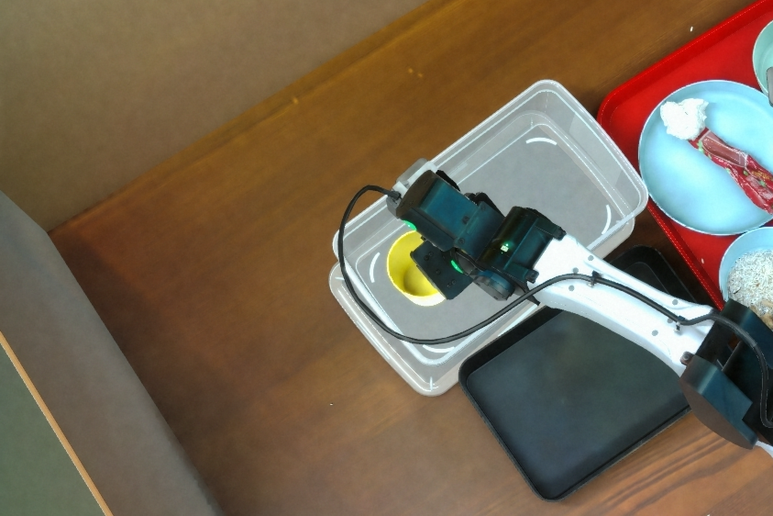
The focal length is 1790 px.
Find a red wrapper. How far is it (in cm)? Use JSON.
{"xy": [754, 173], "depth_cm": 203.8}
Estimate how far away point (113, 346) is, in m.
1.959
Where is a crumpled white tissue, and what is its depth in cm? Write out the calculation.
Pixel: (680, 115)
Edges: (661, 116), (704, 120)
Apparent size = √((704 - 661)² + (120 - 116)²) = 43 px
Real size ≈ 4.9 cm
Depth = focal length · real size / apparent size = 1790 · 4.9 / 43 = 204.0 cm
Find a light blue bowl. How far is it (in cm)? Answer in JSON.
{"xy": [759, 235], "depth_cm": 200.2}
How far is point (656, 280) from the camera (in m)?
2.024
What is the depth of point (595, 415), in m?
1.983
